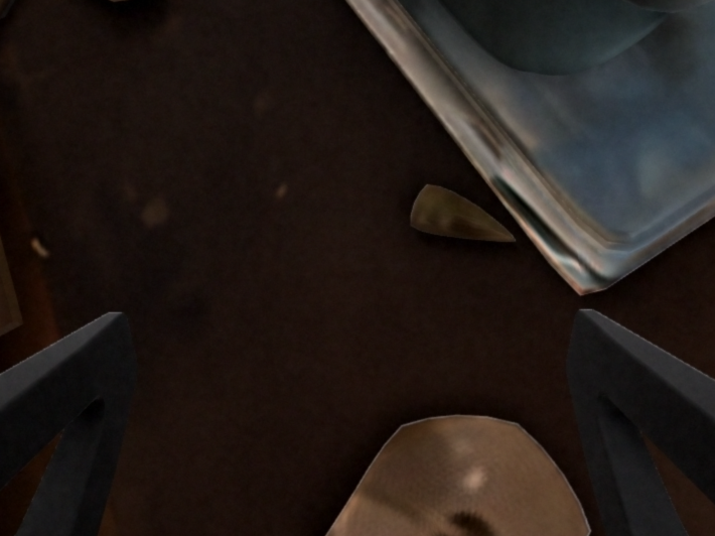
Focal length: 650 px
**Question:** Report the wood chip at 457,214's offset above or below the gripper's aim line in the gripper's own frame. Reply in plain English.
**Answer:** Go 0.034 m down.

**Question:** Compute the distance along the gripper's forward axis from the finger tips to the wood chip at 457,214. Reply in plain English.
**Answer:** The wood chip at 457,214: 0.101 m.

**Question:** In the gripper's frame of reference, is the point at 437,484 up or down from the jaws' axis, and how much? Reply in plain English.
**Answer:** Looks like 0.091 m down.

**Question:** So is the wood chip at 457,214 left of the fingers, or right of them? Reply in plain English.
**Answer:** For the wood chip at 457,214, it's right.

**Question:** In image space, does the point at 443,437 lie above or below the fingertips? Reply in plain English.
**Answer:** The point at 443,437 appears below the fingertips in the image.

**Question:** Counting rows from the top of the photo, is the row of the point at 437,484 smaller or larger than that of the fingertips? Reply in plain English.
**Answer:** The row number is larger for the point at 437,484.

